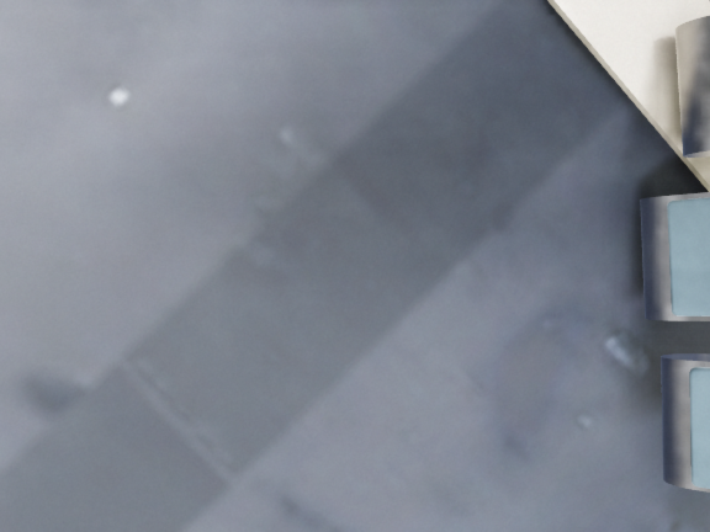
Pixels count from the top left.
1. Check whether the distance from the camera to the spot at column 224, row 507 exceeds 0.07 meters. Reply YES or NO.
YES
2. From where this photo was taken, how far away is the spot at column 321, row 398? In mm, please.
Roughly 152 millimeters
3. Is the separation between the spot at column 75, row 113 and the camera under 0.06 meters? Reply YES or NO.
NO
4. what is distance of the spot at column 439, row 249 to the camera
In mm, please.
Roughly 152 millimeters
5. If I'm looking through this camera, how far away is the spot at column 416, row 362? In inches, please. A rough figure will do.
Roughly 6 inches
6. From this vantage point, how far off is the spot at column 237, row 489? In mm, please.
Roughly 151 millimeters
